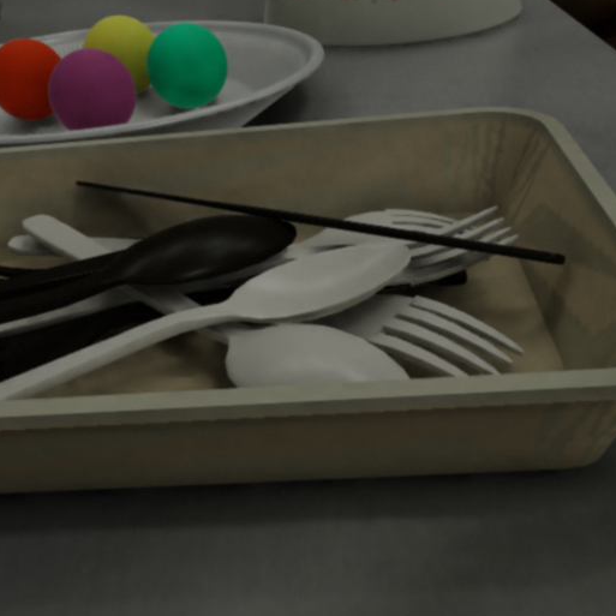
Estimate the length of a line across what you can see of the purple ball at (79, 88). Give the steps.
Physical size ≈ 3.8 cm
Edge pixels: (48, 93), (134, 82)
Size in the image = √((134 - 48)² + (93 - 82)²) = 87 px
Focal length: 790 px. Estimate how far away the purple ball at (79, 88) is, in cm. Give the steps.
Depth = focal length · physical size / size in the image = 790 · 3.8 / 87 = 34.5 cm
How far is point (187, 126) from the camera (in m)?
0.320
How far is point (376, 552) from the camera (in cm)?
15.2
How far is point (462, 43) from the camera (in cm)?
47.3
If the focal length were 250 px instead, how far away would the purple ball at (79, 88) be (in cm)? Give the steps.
Depth = focal length · physical size / size in the image = 250 · 3.8 / 87 = 10.9 cm
